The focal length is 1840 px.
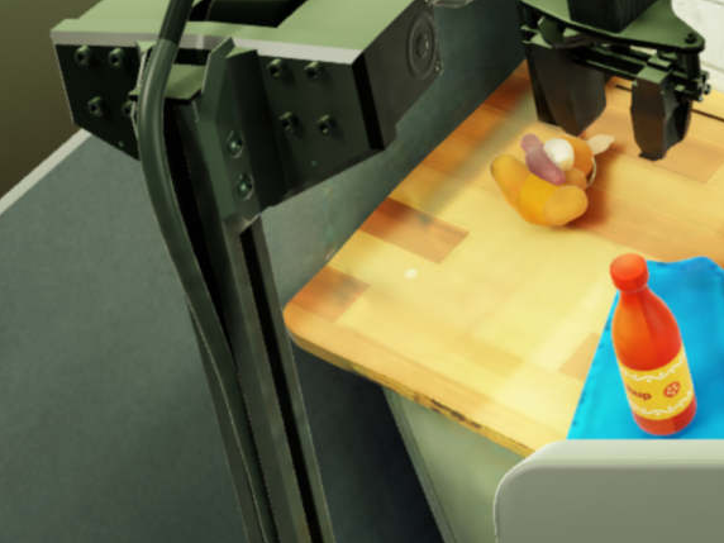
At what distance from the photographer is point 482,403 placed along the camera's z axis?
934mm

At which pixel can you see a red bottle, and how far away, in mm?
(666, 394), 850 mm

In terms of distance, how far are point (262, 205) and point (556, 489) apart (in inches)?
7.07

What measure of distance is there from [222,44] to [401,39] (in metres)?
0.051

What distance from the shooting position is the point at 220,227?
1.714 feet

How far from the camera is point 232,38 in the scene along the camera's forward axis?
51.5 cm

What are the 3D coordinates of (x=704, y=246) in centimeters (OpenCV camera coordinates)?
(18.2, -1.4, 97.0)

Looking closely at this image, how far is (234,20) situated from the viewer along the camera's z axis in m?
0.542

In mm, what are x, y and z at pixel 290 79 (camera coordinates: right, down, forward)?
(-20, -53, 510)

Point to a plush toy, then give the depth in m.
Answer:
[557, 165], 0.997 m

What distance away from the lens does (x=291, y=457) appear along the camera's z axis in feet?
1.909

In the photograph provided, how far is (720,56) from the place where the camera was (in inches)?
40.50

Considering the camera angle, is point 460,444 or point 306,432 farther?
point 460,444

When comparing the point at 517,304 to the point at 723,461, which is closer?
the point at 723,461

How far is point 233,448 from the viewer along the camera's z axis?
1.873ft

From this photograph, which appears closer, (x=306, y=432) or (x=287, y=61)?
(x=287, y=61)

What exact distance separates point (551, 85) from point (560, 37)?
0.029 m

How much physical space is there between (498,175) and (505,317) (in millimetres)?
81

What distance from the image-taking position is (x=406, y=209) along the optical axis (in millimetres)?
1051
